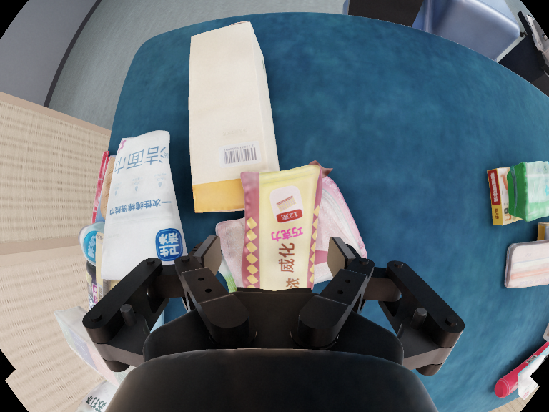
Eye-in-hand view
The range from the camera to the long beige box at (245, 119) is 7.1 inches.
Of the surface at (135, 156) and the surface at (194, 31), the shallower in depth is the surface at (135, 156).
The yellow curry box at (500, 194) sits 6.9 inches from the camera.
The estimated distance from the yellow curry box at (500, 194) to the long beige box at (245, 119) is 12.5 inches.
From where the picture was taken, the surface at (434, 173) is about 8.5 inches away.
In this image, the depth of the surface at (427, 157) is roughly 8.6 inches.
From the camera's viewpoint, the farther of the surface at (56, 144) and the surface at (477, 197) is the surface at (56, 144).
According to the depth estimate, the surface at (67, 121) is 27.7 inches from the camera.
